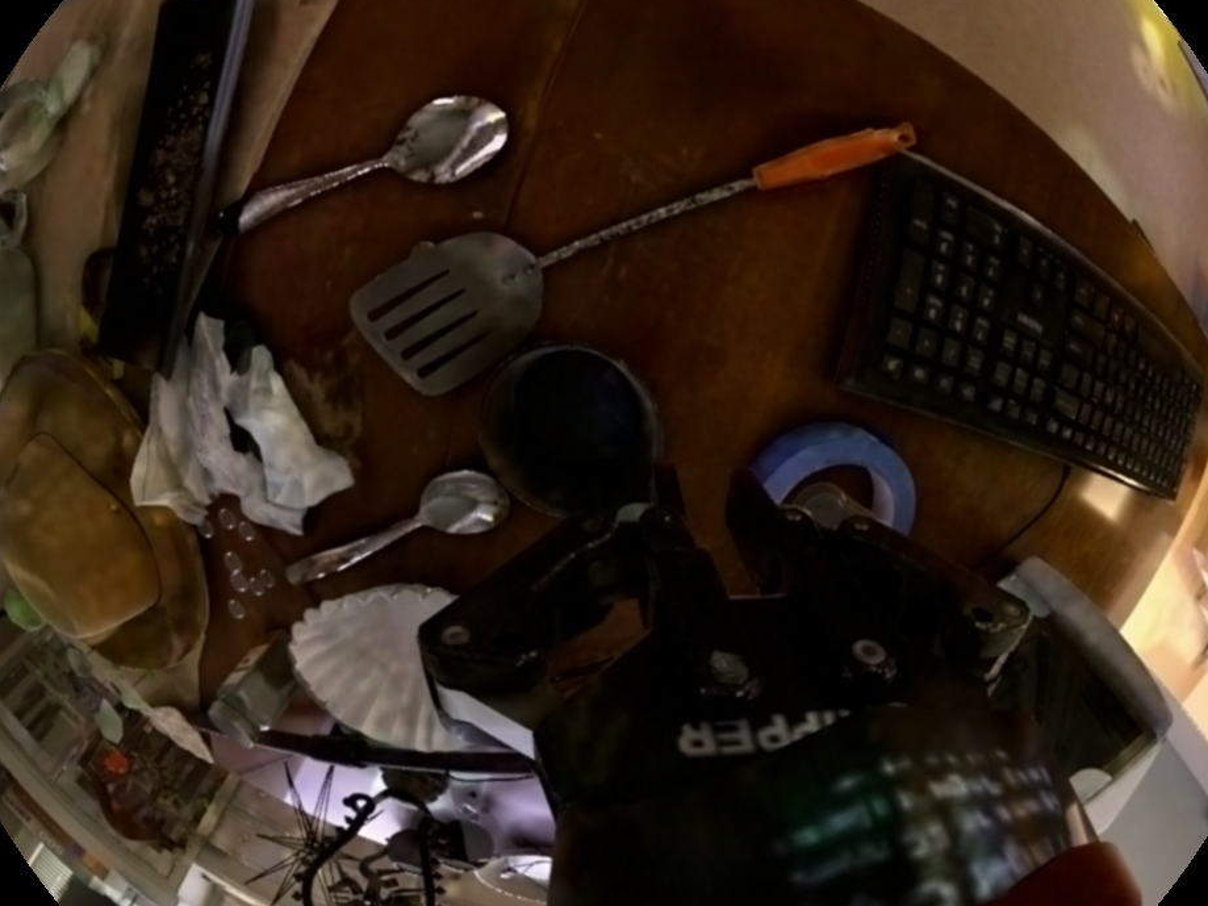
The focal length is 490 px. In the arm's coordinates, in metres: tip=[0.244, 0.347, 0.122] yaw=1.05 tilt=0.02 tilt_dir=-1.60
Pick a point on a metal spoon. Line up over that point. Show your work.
Metal spoon: pixel (434, 141)
Spot straight below the gripper: (675, 412)
Error right in the image ≈ -0.128 m
Error up in the image ≈ 0.147 m
Image right, in the arm's axes = (cos(yaw), sin(yaw)) = (cos(1.05), sin(1.05)) = (0.498, 0.867)
Image up, in the arm's axes = (-sin(yaw), cos(yaw)) = (-0.867, 0.498)
Move = error right · image right + error up · image up = -0.128 · (0.498, 0.867) + 0.147 · (-0.867, 0.498) = (-0.191, -0.038) m
New position = tip + move = (0.244, 0.347) + (-0.191, -0.038) = (0.053, 0.309) m
Length of the move = √((-0.191)² + (-0.038)²) = 0.195 m
Already lined up (within 0.02 m)? 0.195 ≥ 0.02, so no
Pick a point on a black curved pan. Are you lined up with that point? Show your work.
Black curved pan: pixel (204, 91)
Spot straight below the gripper: (675, 412)
Error right in the image ≈ -0.294 m
Error up in the image ≈ 0.220 m
Image right, in the arm's axes = (cos(yaw), sin(yaw)) = (cos(1.05), sin(1.05)) = (0.498, 0.867)
Image up, in the arm's axes = (-sin(yaw), cos(yaw)) = (-0.867, 0.498)
Move = error right · image right + error up · image up = -0.294 · (0.498, 0.867) + 0.220 · (-0.867, 0.498) = (-0.337, -0.145) m
New position = tip + move = (0.244, 0.347) + (-0.337, -0.145) = (-0.093, 0.202) m
Length of the move = √((-0.337)² + (-0.145)²) = 0.367 m
Lined up (within 0.02 m)? 0.367 ≥ 0.02, so no
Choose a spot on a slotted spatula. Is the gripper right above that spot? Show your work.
Slotted spatula: pixel (506, 284)
Spot straight below the gripper: (675, 412)
Error right in the image ≈ -0.087 m
Error up in the image ≈ 0.068 m
Image right, in the arm's axes = (cos(yaw), sin(yaw)) = (cos(1.05), sin(1.05)) = (0.498, 0.867)
Image up, in the arm's axes = (-sin(yaw), cos(yaw)) = (-0.867, 0.498)
Move = error right · image right + error up · image up = -0.087 · (0.498, 0.867) + 0.068 · (-0.867, 0.498) = (-0.102, -0.042) m
New position = tip + move = (0.244, 0.347) + (-0.102, -0.042) = (0.142, 0.305) m
Length of the move = √((-0.102)² + (-0.042)²) = 0.110 m
Lined up (within 0.02 m)? 0.110 ≥ 0.02, so no
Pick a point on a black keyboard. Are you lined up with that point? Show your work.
Black keyboard: pixel (1075, 388)
Spot straight below the gripper: (675, 412)
Error right in the image ≈ 0.280 m
Error up in the image ≈ 0.040 m
Image right, in the arm's axes = (cos(yaw), sin(yaw)) = (cos(1.05), sin(1.05)) = (0.498, 0.867)
Image up, in the arm's axes = (-sin(yaw), cos(yaw)) = (-0.867, 0.498)
Move = error right · image right + error up · image up = 0.280 · (0.498, 0.867) + 0.040 · (-0.867, 0.498) = (0.105, 0.263) m
New position = tip + move = (0.244, 0.347) + (0.105, 0.263) = (0.349, 0.610) m
Length of the move = √(0.105² + 0.263²) = 0.283 m
Lined up (within 0.02 m)? 0.283 ≥ 0.02, so no
